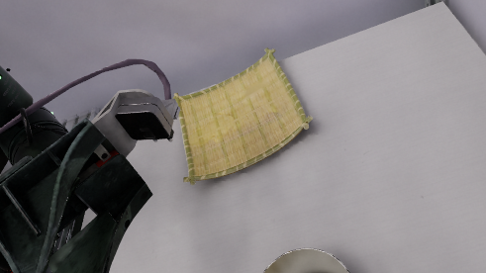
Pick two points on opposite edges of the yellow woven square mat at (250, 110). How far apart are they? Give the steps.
Real size ≈ 21.1 cm
Edge pixels: (184, 143), (293, 89)
Size in the image = √((293 − 184)² + (143 − 89)²) = 122 px
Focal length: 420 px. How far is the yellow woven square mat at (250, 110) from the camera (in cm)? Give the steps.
Distance from the camera = focal length × real size ÷ size in the image = 420 × 21.1 ÷ 122 = 72.6 cm
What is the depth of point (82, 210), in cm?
38.4
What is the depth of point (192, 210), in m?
0.637
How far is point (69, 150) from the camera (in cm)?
32.4
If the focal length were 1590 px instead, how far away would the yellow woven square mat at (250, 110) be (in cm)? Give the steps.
Distance from the camera = focal length × real size ÷ size in the image = 1590 × 21.1 ÷ 122 = 275.0 cm
